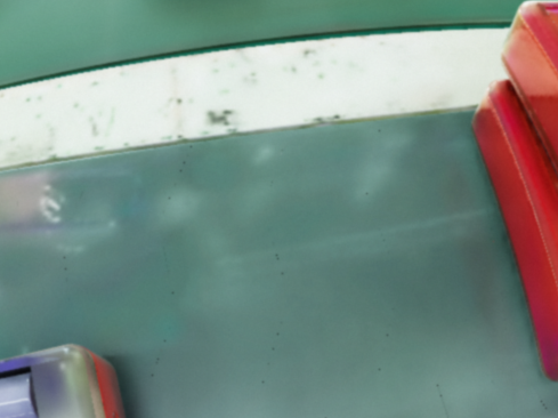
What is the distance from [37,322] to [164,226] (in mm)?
62

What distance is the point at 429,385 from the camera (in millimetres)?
158

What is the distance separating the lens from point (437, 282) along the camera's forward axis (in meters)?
0.174

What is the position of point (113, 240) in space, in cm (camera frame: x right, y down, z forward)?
(-6.3, 1.2, 18.3)

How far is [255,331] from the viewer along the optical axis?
0.168m

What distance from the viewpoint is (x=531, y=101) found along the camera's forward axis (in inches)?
6.19

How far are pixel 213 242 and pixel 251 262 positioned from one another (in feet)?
0.052

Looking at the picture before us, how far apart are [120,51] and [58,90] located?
0.128 feet

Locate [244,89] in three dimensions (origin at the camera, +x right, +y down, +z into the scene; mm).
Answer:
(-14, -52, 212)

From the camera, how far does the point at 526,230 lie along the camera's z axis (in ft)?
0.525

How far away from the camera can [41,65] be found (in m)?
0.233

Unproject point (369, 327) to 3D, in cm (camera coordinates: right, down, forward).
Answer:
(3.1, 4.1, 16.8)

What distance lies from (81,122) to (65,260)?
2.53 inches

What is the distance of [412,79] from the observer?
213 mm

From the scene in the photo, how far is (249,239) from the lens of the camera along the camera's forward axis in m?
0.183

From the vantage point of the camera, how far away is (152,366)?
0.531ft

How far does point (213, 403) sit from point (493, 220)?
4.90 inches
